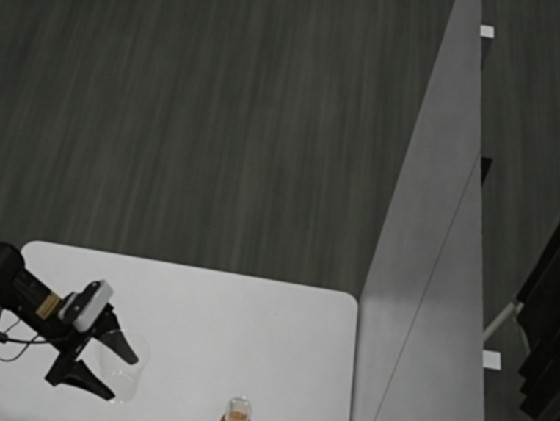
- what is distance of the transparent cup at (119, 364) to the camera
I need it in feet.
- 5.3 feet
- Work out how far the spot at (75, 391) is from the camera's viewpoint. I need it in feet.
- 6.1 feet
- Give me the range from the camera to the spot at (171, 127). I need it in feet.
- 10.9 feet
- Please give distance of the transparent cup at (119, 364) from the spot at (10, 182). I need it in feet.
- 5.2 feet
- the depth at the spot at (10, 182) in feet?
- 10.2 feet
